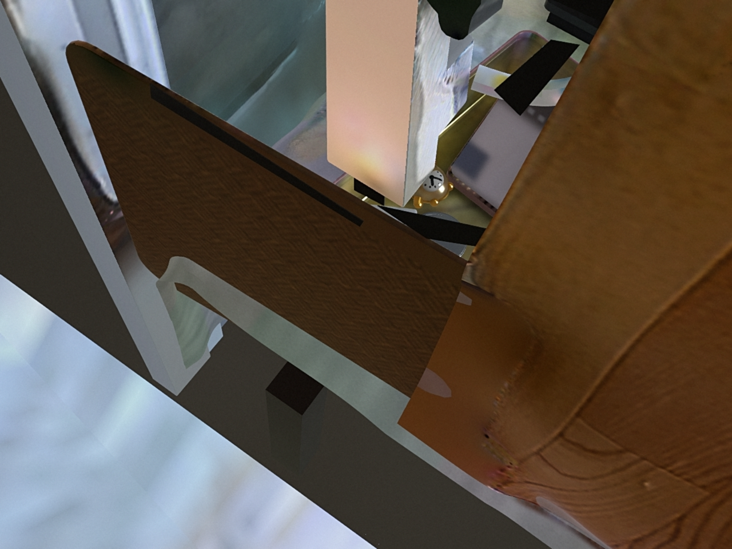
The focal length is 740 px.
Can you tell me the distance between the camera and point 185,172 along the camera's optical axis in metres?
0.518

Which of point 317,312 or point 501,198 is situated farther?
point 501,198

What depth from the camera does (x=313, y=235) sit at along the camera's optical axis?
48.3 cm

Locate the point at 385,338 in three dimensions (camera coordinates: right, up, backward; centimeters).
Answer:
(1.4, -4.7, -54.8)

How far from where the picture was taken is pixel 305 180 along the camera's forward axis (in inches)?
17.05

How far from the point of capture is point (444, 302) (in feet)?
1.491

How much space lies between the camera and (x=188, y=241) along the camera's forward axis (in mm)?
621

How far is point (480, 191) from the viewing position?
0.698 meters

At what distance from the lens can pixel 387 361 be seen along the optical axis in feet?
1.904

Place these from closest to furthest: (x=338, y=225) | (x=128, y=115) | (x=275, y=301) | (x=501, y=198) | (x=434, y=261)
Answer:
(x=434, y=261) < (x=338, y=225) < (x=128, y=115) < (x=275, y=301) < (x=501, y=198)

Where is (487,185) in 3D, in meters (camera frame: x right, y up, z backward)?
(0.115, 0.084, -0.702)

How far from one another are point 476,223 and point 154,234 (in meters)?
0.294

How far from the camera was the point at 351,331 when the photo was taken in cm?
57.4

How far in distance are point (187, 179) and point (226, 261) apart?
3.99 inches

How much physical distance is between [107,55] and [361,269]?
206 mm

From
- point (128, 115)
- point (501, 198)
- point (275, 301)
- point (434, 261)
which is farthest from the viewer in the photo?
point (501, 198)

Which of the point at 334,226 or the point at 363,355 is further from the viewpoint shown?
the point at 363,355

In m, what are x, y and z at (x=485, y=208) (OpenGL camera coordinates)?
(0.113, 0.062, -0.697)

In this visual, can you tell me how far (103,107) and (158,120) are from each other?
57mm

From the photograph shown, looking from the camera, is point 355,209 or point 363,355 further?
point 363,355

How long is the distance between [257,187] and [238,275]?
0.519 feet

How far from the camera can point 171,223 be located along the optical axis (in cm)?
61.0

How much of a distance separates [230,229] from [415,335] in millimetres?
159
